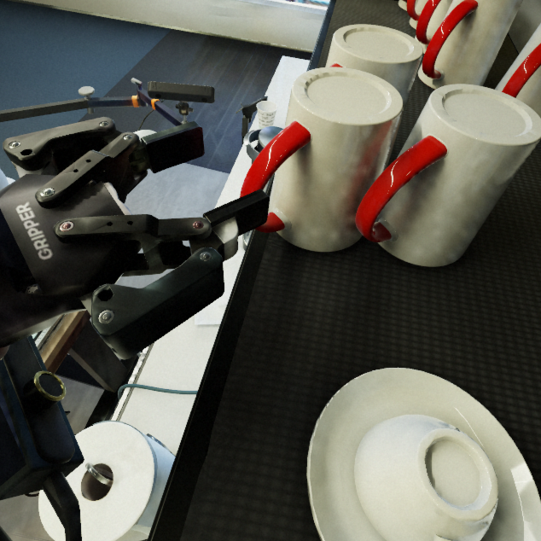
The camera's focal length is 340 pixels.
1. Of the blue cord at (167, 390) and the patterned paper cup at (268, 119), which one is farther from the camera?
the patterned paper cup
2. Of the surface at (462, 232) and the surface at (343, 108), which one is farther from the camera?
the surface at (462, 232)
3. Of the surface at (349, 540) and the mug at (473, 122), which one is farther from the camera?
the mug at (473, 122)
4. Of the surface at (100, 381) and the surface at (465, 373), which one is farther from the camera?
the surface at (100, 381)
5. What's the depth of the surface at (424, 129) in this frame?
22.7 cm
